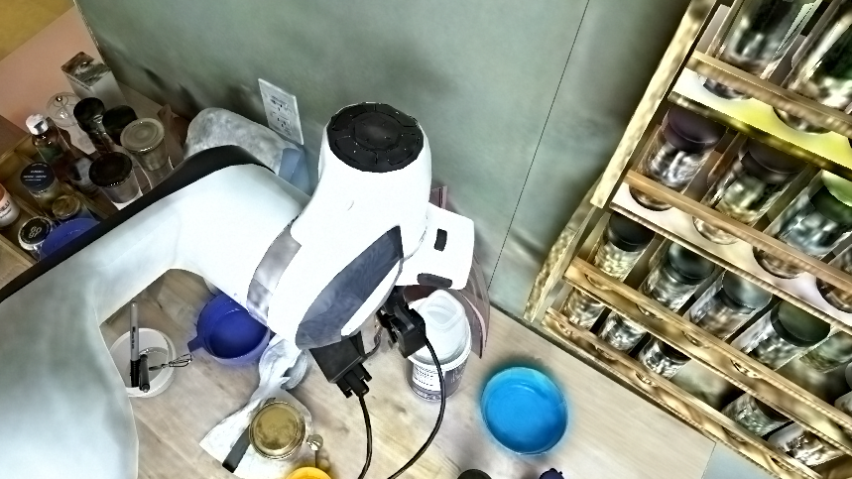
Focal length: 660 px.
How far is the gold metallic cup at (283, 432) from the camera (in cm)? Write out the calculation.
Real size: about 7.3 cm
Edges: (250, 422), (303, 438)
Size in the image = sqrt((303 - 250)^2 + (438 - 422)^2) = 55 px
Depth = focal length * real size / size in the image = 660 * 7.3 / 55 = 87.6 cm
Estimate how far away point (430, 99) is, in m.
0.77
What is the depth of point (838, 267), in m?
0.48
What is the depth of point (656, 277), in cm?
60.8
